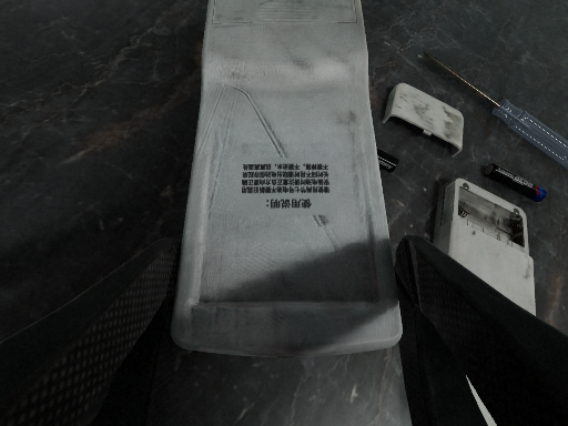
The black battery at (x=490, y=173) sits twenty-three centimetres from the camera.
From where the picture was taken, the spot at (x=416, y=274) is about seven centimetres away.
Of the screwdriver at (x=540, y=140) and the white remote control at (x=323, y=272), the one in front from the camera's view is the white remote control.
The z-distance from the camera to the spot at (x=473, y=130) is twenty-six centimetres.
Seen from the camera, the spot at (x=453, y=92) lies at a depth of twenty-seven centimetres.
The spot at (x=455, y=112) lies at roughly twenty-four centimetres from the camera.
